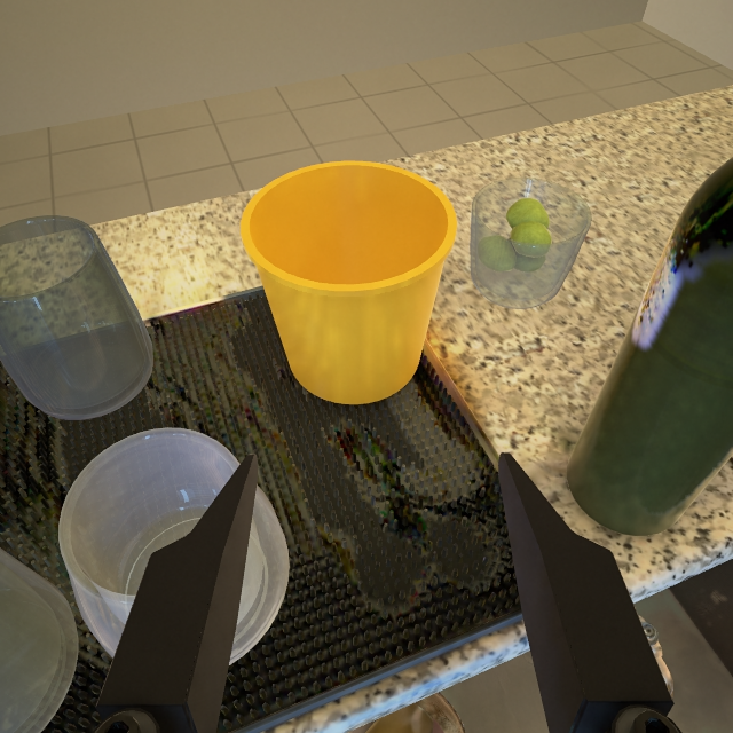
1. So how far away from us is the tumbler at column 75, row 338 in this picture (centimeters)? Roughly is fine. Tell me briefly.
Maybe 34 centimeters.
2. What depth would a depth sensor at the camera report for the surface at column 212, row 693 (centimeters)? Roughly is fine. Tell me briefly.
Looks like 10 centimeters.
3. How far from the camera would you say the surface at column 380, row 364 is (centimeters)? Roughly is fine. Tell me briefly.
Maybe 36 centimeters.
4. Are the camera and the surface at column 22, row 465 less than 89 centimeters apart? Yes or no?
Yes
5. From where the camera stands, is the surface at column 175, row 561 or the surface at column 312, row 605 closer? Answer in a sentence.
The closer one is the surface at column 175, row 561.
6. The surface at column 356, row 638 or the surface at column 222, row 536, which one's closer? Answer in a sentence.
The surface at column 222, row 536 is nearer the lens.
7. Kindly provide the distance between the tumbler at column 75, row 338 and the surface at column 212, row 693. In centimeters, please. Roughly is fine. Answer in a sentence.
I get 29 centimeters.
